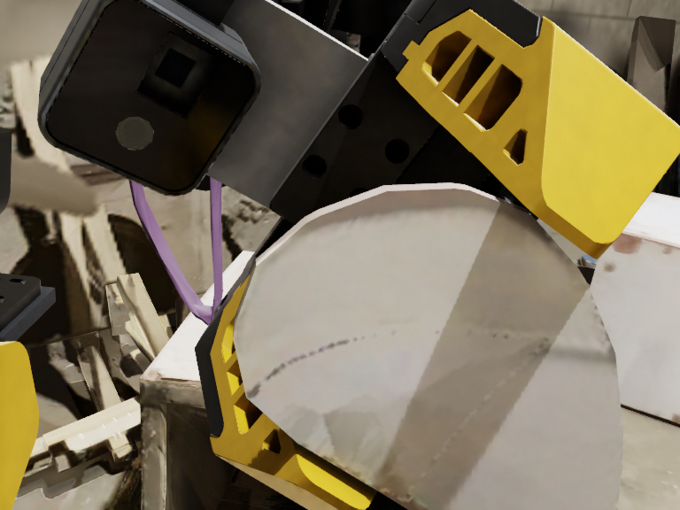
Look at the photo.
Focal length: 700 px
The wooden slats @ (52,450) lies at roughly 83.7 cm from the camera.
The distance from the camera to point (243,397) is 15.3 cm.
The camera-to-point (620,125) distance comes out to 11.7 cm.
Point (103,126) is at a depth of 16.4 cm.
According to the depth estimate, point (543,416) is 12.5 cm from the camera.
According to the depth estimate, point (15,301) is 49.5 cm from the camera.
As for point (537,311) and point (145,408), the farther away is point (145,408).
